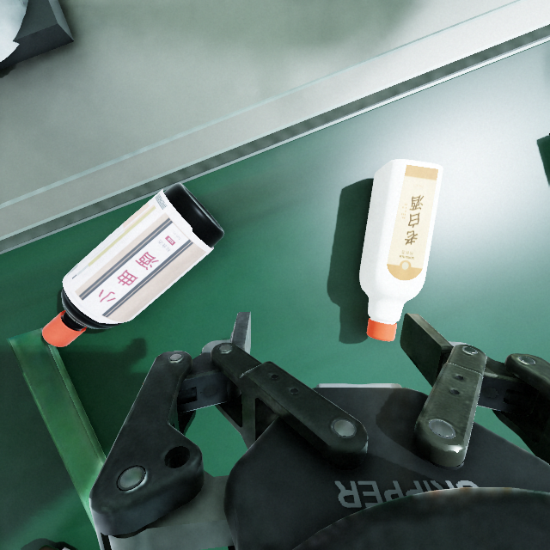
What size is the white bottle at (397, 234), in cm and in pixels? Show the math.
Physical size ≈ 16.1 cm
Endpoints: (383, 323), (410, 160)
Size in pixels = sqrt((410 - 383)^2 + (323 - 160)^2) = 165 px
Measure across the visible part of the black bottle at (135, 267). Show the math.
Physical size ≈ 7.2 cm
Endpoints: (109, 236), (160, 295)
Size in pixels = sqrt((160 - 109)^2 + (295 - 236)^2) = 78 px
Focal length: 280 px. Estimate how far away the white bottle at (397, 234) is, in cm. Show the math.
Depth = focal length * physical size / size in pixels = 280 * 16.1 / 165 = 27.3 cm
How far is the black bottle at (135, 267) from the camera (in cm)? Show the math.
Depth = focal length * physical size / size in pixels = 280 * 7.2 / 78 = 25.8 cm
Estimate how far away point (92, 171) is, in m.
0.294
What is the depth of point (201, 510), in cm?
6.4
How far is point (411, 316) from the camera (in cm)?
15.1
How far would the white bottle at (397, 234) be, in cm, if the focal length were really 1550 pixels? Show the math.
Depth = focal length * physical size / size in pixels = 1550 * 16.1 / 165 = 151.2 cm
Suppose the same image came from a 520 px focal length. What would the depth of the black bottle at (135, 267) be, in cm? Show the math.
Depth = focal length * physical size / size in pixels = 520 * 7.2 / 78 = 48.0 cm
